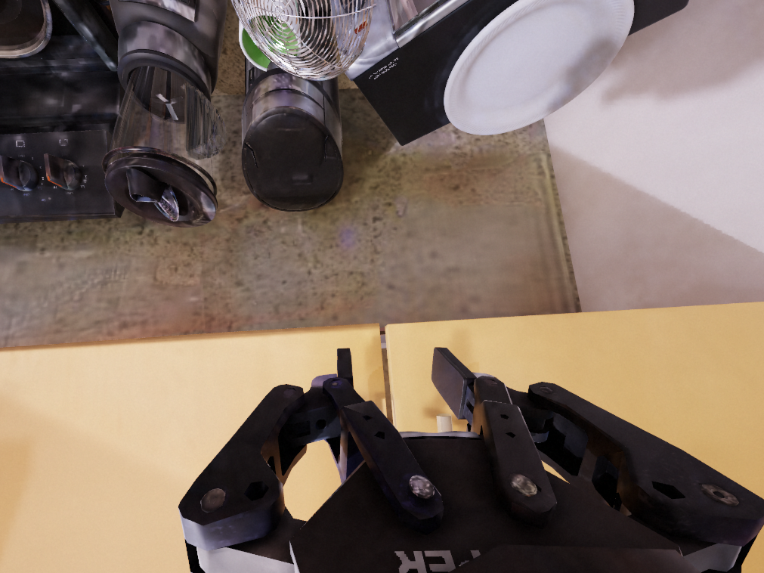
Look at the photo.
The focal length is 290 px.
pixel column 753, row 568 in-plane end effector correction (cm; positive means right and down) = (+31.5, +19.9)
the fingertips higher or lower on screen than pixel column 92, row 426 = higher
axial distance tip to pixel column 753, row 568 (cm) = 1.8
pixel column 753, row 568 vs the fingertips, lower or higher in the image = lower
